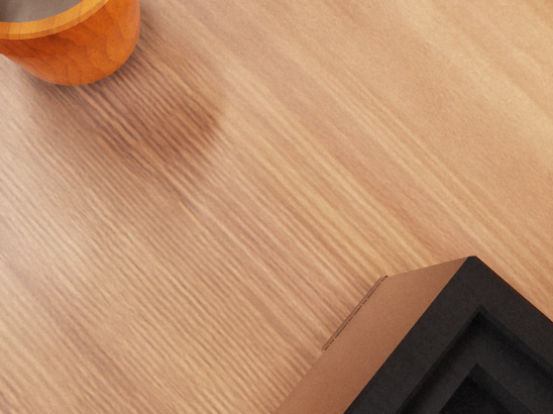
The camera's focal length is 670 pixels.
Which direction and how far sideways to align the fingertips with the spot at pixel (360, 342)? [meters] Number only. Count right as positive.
+0.023
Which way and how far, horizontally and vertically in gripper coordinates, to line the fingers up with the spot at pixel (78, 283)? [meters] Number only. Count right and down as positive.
(-0.058, +0.038)
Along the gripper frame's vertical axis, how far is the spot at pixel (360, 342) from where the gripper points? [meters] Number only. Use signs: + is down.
+0.025
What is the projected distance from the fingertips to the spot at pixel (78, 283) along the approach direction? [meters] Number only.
0.111
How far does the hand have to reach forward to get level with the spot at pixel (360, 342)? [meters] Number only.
0.058
